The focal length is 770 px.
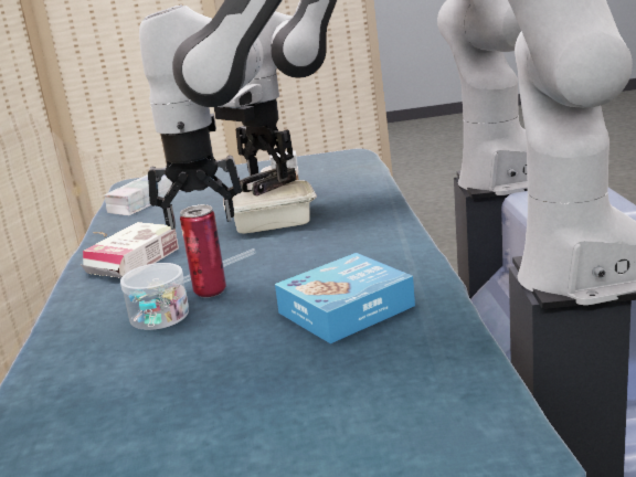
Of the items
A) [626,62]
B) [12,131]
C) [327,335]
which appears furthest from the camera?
[12,131]

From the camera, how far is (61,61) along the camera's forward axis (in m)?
2.089

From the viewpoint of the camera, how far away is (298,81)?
7.560ft

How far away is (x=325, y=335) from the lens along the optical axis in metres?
1.090

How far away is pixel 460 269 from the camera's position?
5.803 feet

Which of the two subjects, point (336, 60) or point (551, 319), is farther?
point (336, 60)

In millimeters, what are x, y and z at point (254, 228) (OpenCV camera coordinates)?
(-127, -21, 1531)

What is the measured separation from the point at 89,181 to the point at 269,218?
897 mm

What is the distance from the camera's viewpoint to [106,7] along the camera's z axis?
207.3 cm

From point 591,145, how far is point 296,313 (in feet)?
1.558

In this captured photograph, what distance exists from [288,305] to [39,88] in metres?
1.266

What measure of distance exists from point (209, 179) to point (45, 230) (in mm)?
1082

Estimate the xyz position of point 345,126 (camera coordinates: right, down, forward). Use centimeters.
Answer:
(8.4, -34.9, 240.9)

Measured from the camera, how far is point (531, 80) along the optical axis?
3.573ft

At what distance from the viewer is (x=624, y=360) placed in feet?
3.850

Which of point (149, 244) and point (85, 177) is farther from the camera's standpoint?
point (85, 177)

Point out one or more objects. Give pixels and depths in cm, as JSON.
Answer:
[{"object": "clear tub", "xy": [159, 309], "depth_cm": 117.0}, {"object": "blue cookie box", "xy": [341, 298], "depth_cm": 110.2}, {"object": "beige food container", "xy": [276, 218], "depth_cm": 152.9}, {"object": "red soda can", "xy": [193, 231], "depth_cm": 122.4}]

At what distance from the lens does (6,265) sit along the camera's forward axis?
6.518ft
